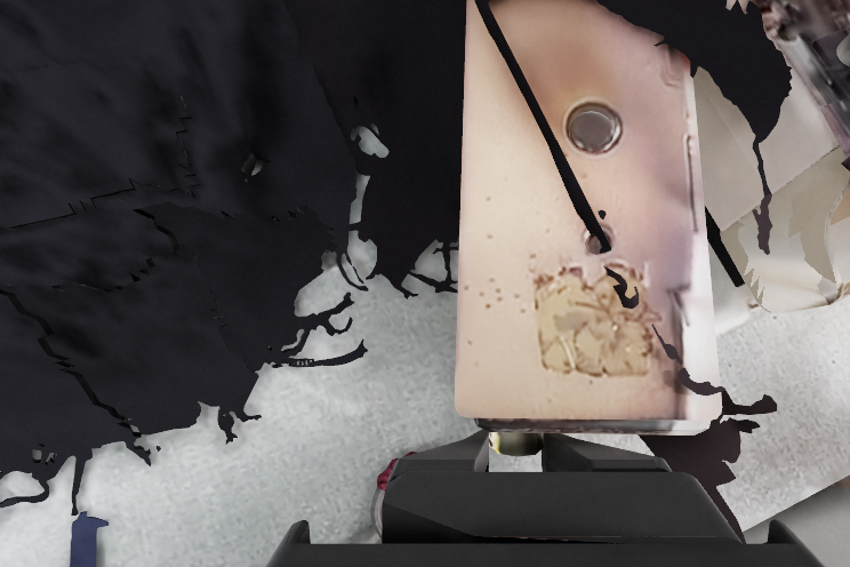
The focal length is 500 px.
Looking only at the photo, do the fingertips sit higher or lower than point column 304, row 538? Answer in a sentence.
The fingertips are higher in the photo.
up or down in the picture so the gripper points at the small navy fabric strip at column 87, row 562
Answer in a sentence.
From the wrist cam's viewpoint, getting the tool on the small navy fabric strip at column 87, row 562 means going down.
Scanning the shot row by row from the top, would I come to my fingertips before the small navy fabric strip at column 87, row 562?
Yes.
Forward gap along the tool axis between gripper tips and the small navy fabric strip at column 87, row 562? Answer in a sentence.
In the gripper's forward direction, the gap from the tips to the small navy fabric strip at column 87, row 562 measures 1.1 in.
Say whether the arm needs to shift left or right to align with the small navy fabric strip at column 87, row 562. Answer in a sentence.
The lateral correction needed for the small navy fabric strip at column 87, row 562 is to the left.
